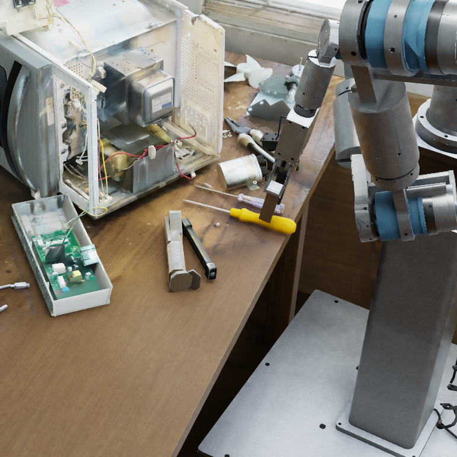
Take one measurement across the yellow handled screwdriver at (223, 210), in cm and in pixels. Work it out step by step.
Physical size ~ 21.8 cm
Edge pixels: (182, 200), (295, 228)
Apparent size = sqrt((295 - 182)**2 + (228 - 200)**2) = 116 px
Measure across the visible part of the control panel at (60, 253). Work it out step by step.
Physical size ~ 10.8 cm
Edge pixels: (31, 265), (90, 241)
Apparent size = sqrt((90 - 31)**2 + (265 - 241)**2) = 64 px
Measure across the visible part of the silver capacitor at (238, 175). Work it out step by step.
Physical size ~ 9.4 cm
Edge pixels: (220, 181), (267, 168)
Apparent size = sqrt((267 - 220)**2 + (181 - 168)**2) = 49 px
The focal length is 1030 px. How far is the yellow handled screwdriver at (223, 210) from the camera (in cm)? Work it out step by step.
Depth = focal length * physical size / apparent size = 1030 * 21.8 / 116 = 193.6 cm
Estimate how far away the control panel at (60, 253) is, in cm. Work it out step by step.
Depth = focal length * physical size / apparent size = 1030 * 10.8 / 64 = 173.8 cm
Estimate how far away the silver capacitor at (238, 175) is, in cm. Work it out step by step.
Depth = focal length * physical size / apparent size = 1030 * 9.4 / 49 = 197.6 cm
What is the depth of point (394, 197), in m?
1.40
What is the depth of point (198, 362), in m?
1.58
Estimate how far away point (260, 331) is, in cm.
272.1
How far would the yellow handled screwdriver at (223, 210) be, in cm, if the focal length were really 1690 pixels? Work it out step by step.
Depth = focal length * physical size / apparent size = 1690 * 21.8 / 116 = 317.6 cm
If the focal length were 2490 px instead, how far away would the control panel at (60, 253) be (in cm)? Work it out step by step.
Depth = focal length * physical size / apparent size = 2490 * 10.8 / 64 = 420.2 cm
